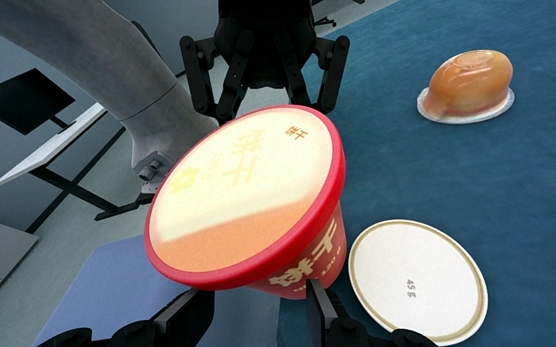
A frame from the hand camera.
1. Along the line the hand is pointing, how far ahead of the fingertips does the small orange snack cup at pixel (452, 95) lie?
Still 9.9 cm.
2. left/right + up/down from the gripper's centerline to the small orange snack cup at pixel (452, 95)
Move the gripper 20.6 cm to the right and 16.6 cm up.
